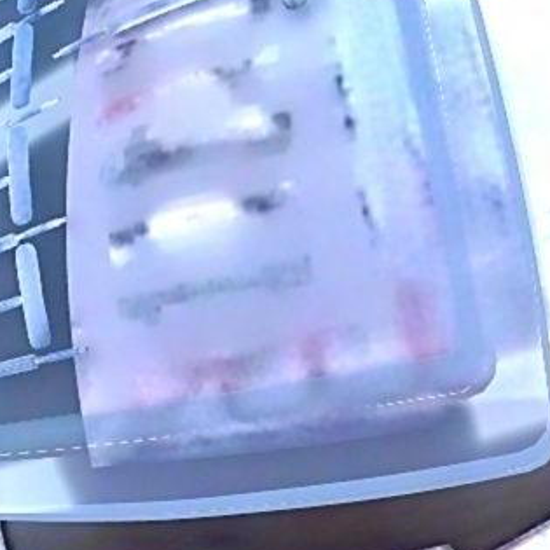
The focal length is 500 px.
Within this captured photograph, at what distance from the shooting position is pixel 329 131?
0.384 ft

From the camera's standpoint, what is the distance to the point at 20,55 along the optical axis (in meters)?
0.139

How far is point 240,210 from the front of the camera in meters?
0.123

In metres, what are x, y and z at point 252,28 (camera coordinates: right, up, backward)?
(-0.009, 0.065, -0.123)

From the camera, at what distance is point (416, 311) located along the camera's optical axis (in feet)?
0.366

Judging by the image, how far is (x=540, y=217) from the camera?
10.3 centimetres

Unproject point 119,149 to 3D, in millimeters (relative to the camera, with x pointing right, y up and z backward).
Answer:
(-45, 35, -134)

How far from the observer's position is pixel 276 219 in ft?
0.396

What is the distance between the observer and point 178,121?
0.129 metres

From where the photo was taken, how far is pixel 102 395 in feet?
0.448

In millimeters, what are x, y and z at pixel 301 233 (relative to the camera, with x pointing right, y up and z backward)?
(6, 10, -119)

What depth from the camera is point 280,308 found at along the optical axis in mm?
121

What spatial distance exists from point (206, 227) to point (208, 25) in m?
0.056

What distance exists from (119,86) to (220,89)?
0.108 ft

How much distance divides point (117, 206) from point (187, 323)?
3.8cm

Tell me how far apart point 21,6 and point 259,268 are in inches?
4.91

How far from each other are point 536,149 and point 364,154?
1.62 inches

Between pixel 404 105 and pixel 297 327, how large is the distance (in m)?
0.059
